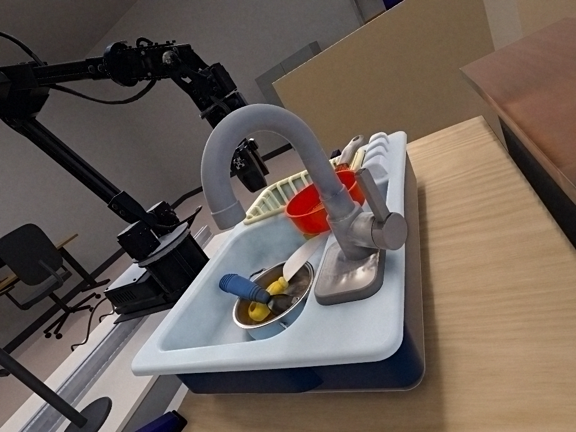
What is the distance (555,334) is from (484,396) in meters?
0.067

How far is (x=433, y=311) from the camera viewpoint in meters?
0.289

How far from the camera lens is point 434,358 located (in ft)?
0.824

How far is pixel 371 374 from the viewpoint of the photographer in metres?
0.230

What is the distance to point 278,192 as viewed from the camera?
585 millimetres

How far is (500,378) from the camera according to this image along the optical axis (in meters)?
0.216

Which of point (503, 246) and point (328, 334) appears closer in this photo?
point (328, 334)

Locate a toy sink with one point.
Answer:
[377, 305]

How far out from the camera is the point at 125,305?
0.571 meters

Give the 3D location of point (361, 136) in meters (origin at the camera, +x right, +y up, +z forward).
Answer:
(0.096, 0.104, 0.420)

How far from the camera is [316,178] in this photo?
9.04 inches

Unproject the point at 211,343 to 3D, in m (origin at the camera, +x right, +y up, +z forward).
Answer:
(-0.088, -0.146, 0.367)

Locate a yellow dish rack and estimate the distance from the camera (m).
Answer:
[282,208], 0.446 m

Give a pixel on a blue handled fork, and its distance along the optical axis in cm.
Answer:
(239, 285), 36.5 cm

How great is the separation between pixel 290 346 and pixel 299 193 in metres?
0.208

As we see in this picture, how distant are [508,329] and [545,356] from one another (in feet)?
0.098

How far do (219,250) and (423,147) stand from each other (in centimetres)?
42.3

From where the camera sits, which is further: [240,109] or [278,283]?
[278,283]

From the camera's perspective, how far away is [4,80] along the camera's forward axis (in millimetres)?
408
